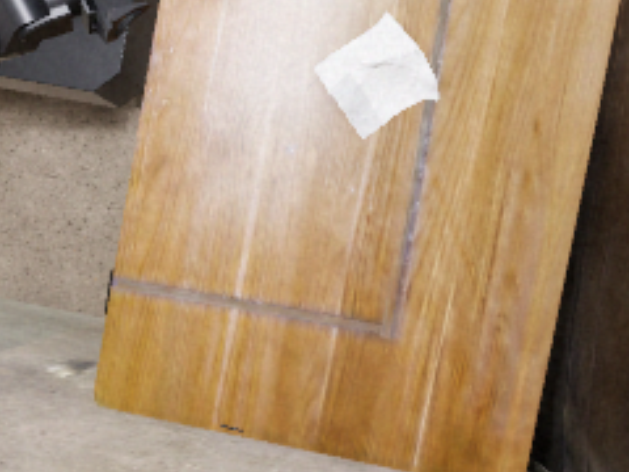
Q: Please report how much more distance separates the camera from point <58, 87> than from point <570, 454>. Give it in feet. Number only.
A: 2.5
Q: What depth would a depth sensor at the camera report for the white tissue located at <357, 77>? Give it in feet. Number only.
A: 4.1
Q: Which of point <40, 132> and point <347, 17> is at the front, depth-wise?
A: point <347, 17>
Q: How much farther into the scene does point <82, 237> lie than point <507, 59>? Give it in feet. Number only.
A: 3.1
Q: Quick sanity check: point <14, 454> more than 8 ft out from the camera?
A: No
Q: Q: distance between point <570, 454> and the white tissue located at <357, 77>? Give it in feet. Number only.
A: 2.3
